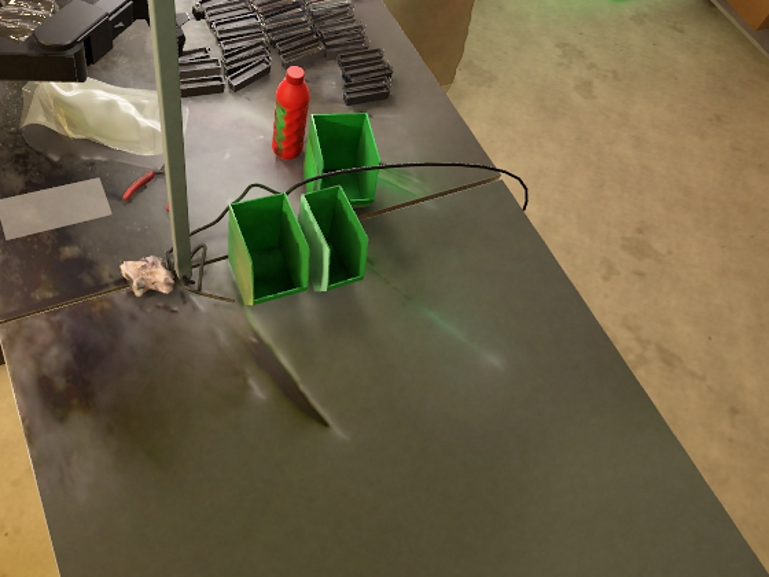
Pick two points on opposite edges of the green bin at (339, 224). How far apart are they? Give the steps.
True size ≈ 21.0 cm
Edges: (325, 188), (343, 285)
Apparent size = √((343 − 325)² + (285 − 188)²) = 99 px
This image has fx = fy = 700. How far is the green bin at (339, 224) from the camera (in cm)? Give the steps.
Distance from the camera = focal length × true size / apparent size = 700 × 21.0 / 99 = 148.5 cm
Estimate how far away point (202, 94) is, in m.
1.796
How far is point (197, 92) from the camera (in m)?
1.786
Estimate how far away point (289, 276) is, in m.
1.564
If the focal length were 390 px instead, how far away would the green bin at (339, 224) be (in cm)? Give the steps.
Distance from the camera = focal length × true size / apparent size = 390 × 21.0 / 99 = 82.7 cm
